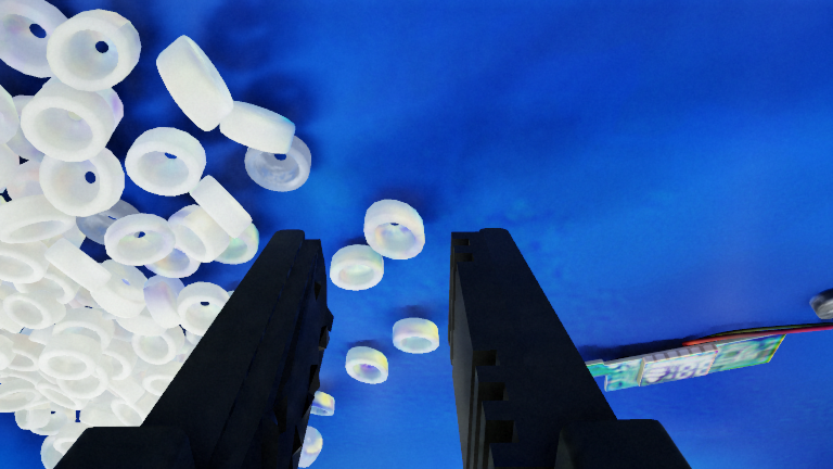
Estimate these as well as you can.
- planar end effector move to the green circuit board at (x=618, y=370): Right 4.4 cm, then down 3.4 cm
- jaws-to-spot at pixel (x=10, y=432) translation: Left 8.0 cm, then down 4.7 cm, then forward 2.2 cm
- up/down move to align with the spot at pixel (x=414, y=395) (tool frame): Down 4.9 cm
- the spot at pixel (x=228, y=258) along-axis offset from the jaw tips: 1.0 cm
- the spot at pixel (x=414, y=395) side-to-side offset relative to the gripper: Right 0.3 cm
